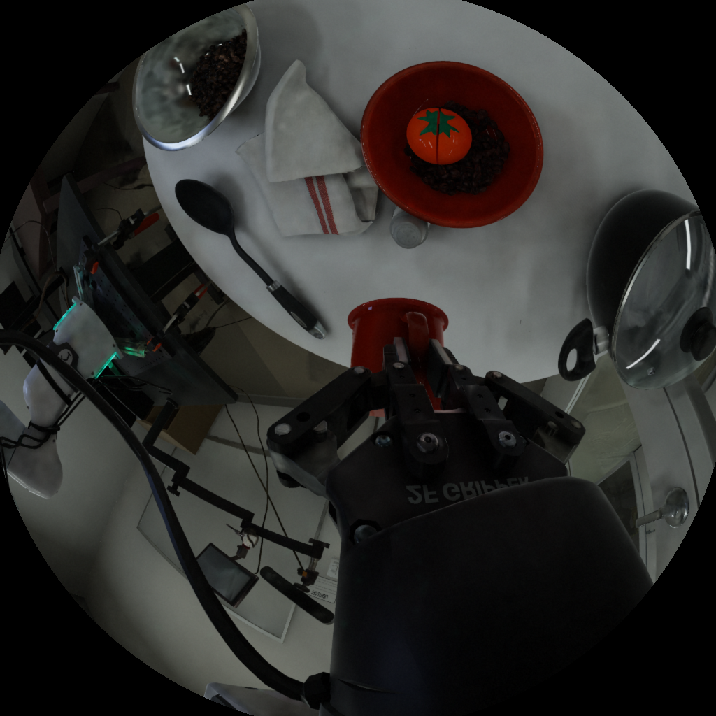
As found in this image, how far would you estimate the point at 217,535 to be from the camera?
51.90 inches

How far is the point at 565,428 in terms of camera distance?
0.078m

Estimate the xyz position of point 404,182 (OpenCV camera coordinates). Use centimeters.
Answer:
(4.7, -17.7, 21.5)

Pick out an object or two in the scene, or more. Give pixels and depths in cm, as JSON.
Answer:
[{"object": "grey shaker", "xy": [412, 226], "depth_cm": 20.8}, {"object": "steel bowl", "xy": [185, 124], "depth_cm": 17.3}, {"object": "white towel", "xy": [295, 175], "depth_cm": 19.6}, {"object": "black pot", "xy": [606, 256], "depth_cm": 16.4}, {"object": "toy tomato", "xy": [439, 142], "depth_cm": 15.0}, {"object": "black serving spoon", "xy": [207, 200], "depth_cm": 27.8}]

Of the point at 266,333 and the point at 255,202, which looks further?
the point at 266,333

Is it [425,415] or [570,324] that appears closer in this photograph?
[425,415]

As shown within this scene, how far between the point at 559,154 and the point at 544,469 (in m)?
0.308

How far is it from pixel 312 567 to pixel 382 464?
481 mm

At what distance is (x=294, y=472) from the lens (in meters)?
0.080

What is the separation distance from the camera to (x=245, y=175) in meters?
0.256

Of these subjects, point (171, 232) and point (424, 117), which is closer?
point (424, 117)

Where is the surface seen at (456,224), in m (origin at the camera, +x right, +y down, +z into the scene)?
(0.092, -0.125, 0.205)

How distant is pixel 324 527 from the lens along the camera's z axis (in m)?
1.270

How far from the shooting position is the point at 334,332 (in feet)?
1.408

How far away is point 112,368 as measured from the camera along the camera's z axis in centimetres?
39.0

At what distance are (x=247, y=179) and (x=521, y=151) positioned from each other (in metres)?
0.321

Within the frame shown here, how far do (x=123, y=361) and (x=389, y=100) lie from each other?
2.836 ft

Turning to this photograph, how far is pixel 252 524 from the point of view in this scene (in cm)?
47.7
